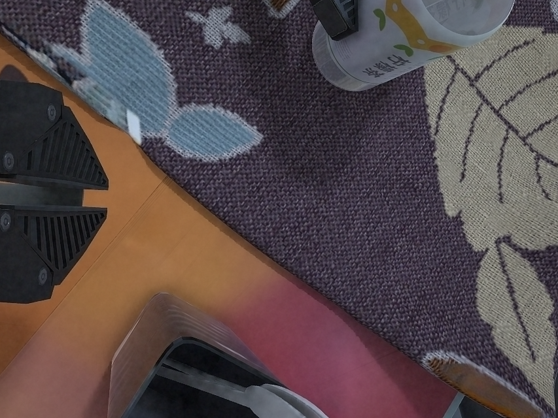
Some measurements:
camera to the spoon @ (252, 398) distance pls
=> roughly 9.0 in
Is the surface at (502, 189) more distant from the camera than 7 in?
=> yes
Judge whether the surface at (112, 57) lies more than 8.9 in away from the camera.
=> yes
Estimate the camera's range to the surface at (557, 243).
=> roughly 15.7 in
does the surface at (68, 208) sit closer to the lens than the surface at (483, 246) does
=> yes
